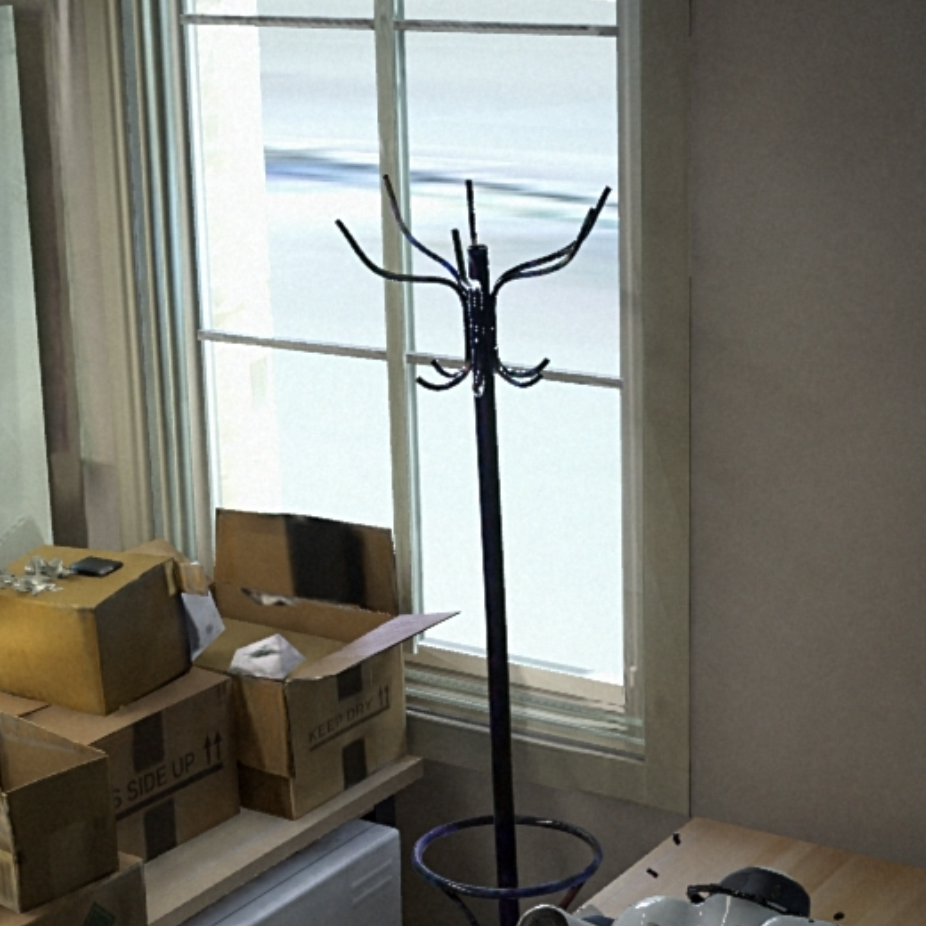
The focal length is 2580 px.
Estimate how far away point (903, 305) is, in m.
3.930
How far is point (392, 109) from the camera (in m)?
4.492
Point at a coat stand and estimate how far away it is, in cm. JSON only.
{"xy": [478, 291], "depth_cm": 405.4}
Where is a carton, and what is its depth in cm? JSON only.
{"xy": [9, 770], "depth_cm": 411.2}
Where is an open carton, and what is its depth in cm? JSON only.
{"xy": [335, 593], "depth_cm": 474.0}
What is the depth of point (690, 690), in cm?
434.3
